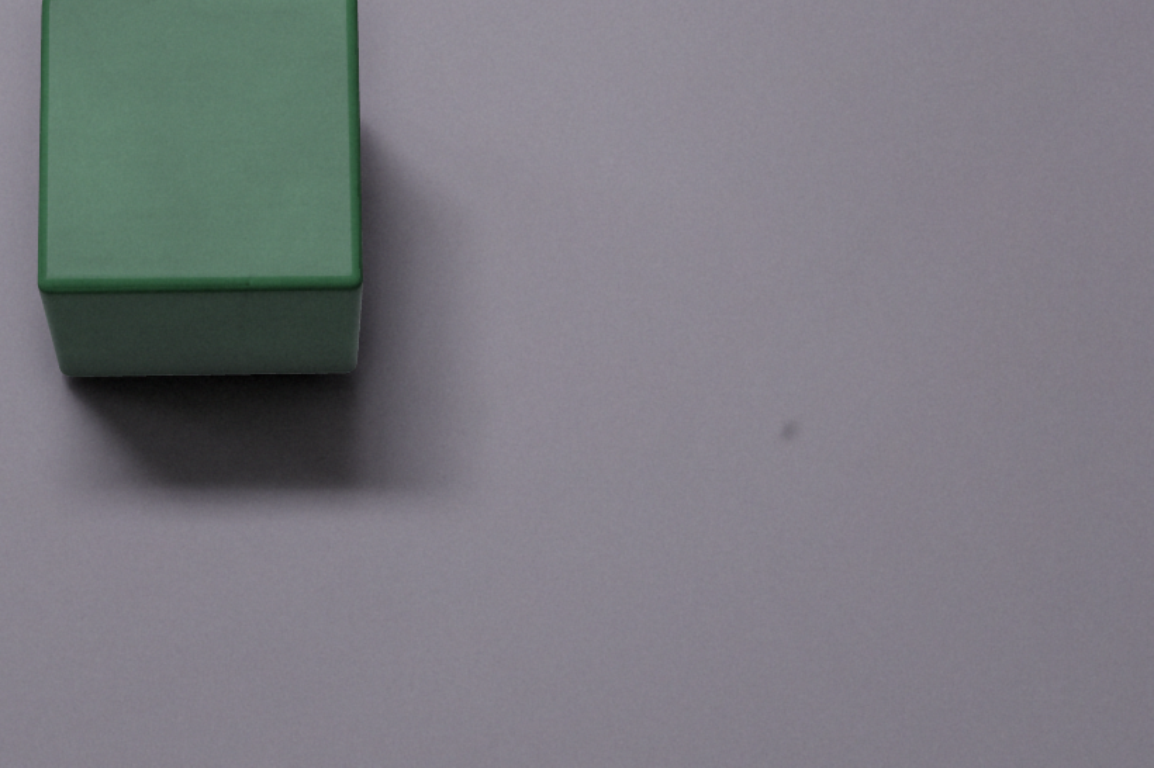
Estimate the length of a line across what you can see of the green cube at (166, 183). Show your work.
Real span ≈ 4.0 cm
Opposite edges: (39, 184), (361, 182)
Apparent span = sqrt((361 - 39)^2 + (184 - 182)^2) = 322 px
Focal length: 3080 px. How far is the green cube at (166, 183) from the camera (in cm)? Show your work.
Depth = focal length * real span / apparent span = 3080 * 4.0 / 322 = 38.3 cm
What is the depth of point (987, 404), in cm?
41.9
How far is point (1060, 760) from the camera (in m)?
0.404
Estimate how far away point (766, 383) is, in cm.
41.9
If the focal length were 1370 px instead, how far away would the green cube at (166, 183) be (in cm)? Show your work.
Depth = focal length * real span / apparent span = 1370 * 4.0 / 322 = 17.0 cm
